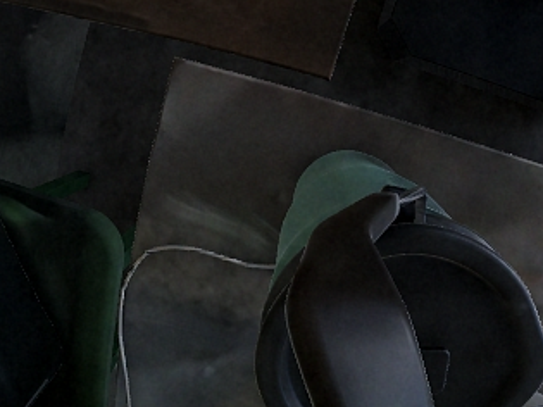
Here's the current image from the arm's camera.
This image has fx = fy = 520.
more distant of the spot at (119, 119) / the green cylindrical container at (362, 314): The spot at (119, 119)
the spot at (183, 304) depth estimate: 397mm
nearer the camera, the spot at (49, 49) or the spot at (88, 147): The spot at (49, 49)
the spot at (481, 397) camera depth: 151mm
